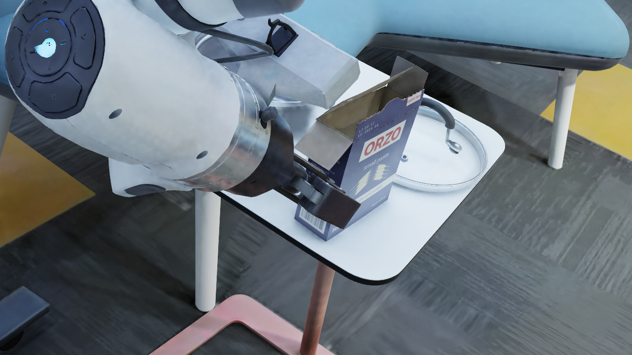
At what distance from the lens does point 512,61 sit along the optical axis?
5.898 ft

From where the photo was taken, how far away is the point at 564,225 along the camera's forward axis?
185.6 centimetres

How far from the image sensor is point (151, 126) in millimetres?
419

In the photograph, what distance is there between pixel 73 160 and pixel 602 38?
1.293 m

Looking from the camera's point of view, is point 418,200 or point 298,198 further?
point 418,200

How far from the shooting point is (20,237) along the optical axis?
1.500 meters

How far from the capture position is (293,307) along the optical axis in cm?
148.4

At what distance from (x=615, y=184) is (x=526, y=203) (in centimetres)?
32.6

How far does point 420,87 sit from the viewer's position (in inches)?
28.46

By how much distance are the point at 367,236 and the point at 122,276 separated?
0.848m

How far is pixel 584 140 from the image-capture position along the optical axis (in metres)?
2.193

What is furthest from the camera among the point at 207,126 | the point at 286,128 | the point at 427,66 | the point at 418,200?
the point at 427,66

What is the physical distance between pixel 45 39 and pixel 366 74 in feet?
2.169

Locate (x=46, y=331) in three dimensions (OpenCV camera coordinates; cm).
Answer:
(-49.0, 28.1, 133.6)

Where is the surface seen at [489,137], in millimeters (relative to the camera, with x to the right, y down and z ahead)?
(223, -52, 945)

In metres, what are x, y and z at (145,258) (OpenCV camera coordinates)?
(-0.351, 0.168, 1.517)

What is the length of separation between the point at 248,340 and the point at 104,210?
45.8 cm

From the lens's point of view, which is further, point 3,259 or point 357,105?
point 3,259

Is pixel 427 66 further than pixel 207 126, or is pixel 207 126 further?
pixel 427 66

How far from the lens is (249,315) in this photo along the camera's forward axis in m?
1.440

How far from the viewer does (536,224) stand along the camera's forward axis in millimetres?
1839

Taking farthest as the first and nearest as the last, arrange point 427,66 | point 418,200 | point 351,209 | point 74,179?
point 427,66, point 74,179, point 418,200, point 351,209

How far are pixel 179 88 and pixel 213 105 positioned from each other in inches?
1.63
